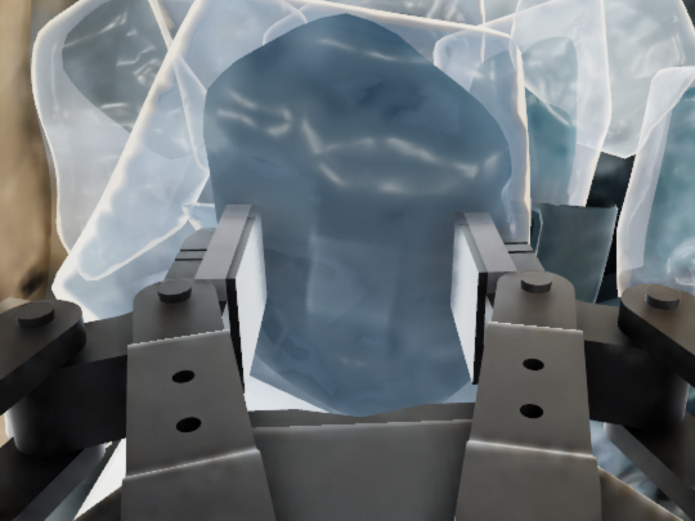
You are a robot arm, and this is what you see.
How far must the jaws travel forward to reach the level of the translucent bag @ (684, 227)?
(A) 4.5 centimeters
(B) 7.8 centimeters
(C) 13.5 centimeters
B

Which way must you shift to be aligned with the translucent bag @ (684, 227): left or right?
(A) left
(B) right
B

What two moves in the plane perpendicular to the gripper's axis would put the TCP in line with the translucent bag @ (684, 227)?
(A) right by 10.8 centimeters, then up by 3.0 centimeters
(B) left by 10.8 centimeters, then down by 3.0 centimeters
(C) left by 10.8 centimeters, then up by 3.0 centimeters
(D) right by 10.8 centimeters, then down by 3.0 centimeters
D

